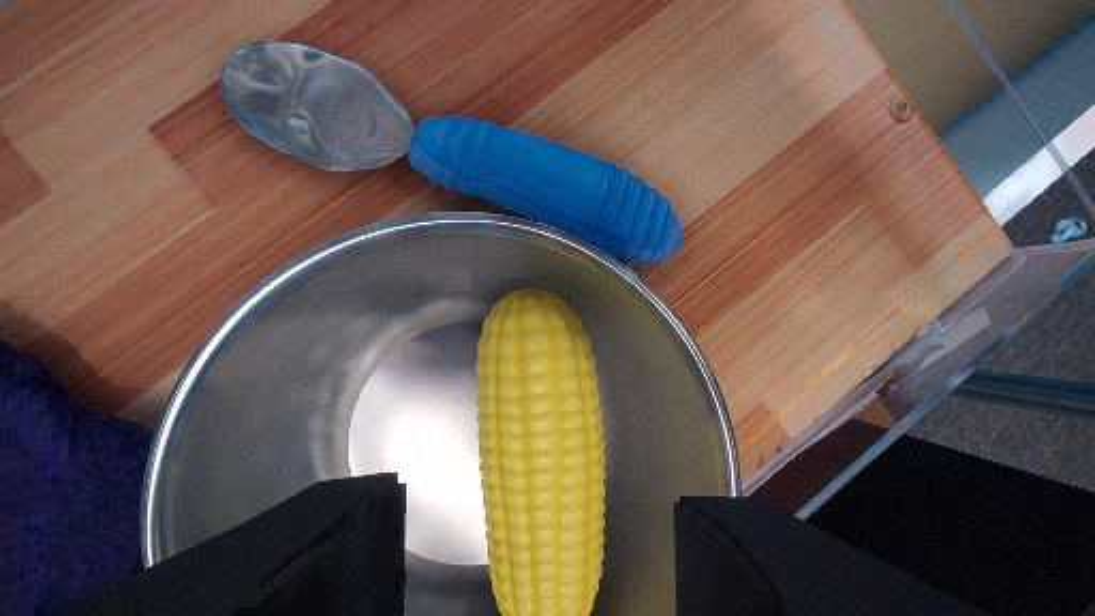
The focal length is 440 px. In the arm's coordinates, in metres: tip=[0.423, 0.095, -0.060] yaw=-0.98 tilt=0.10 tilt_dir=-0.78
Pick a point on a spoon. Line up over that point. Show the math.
Spoon: pixel (516, 167)
Going straight down, the gripper lands at: (527, 474)
Error right in the image ≈ -0.001 m
Error up in the image ≈ 0.075 m
Image right, in the arm's axes = (cos(yaw), sin(yaw)) = (cos(-0.98), sin(-0.98)) = (0.557, -0.830)
Image up, in the arm's axes = (-sin(yaw), cos(yaw)) = (0.830, 0.557)
Move = error right × image right + error up × image up = -0.001 × (0.557, -0.830) + 0.075 × (0.830, 0.557) = (0.062, 0.043) m
Goal = tip + move = (0.423, 0.095) + (0.062, 0.043) = (0.485, 0.138) m
Distance to move = √(0.062² + 0.043²) = 0.075 m
Already lined up (within 0.02 m)? 0.075 ≥ 0.02, so no
